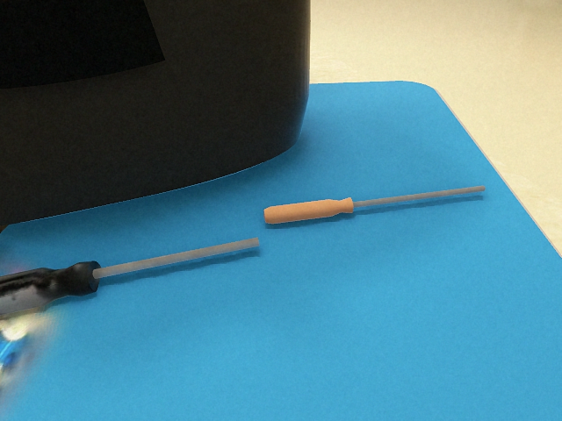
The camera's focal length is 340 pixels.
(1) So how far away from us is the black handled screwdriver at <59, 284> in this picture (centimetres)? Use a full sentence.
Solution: The camera sees the black handled screwdriver at <59, 284> at a depth of 20.5 cm.
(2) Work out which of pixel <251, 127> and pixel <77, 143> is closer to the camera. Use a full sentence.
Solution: Out of pixel <251, 127> and pixel <77, 143>, closest to the camera is pixel <77, 143>.
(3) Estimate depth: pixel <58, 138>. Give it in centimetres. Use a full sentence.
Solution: From the lens, pixel <58, 138> is about 22.3 cm away.
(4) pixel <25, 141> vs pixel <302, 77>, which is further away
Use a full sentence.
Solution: Depth comparison of pixel <25, 141> and pixel <302, 77>: the farther is pixel <302, 77>.
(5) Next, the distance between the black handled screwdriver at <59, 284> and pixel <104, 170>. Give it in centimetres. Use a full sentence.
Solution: The straight-line distance between the black handled screwdriver at <59, 284> and pixel <104, 170> is 8.5 cm.
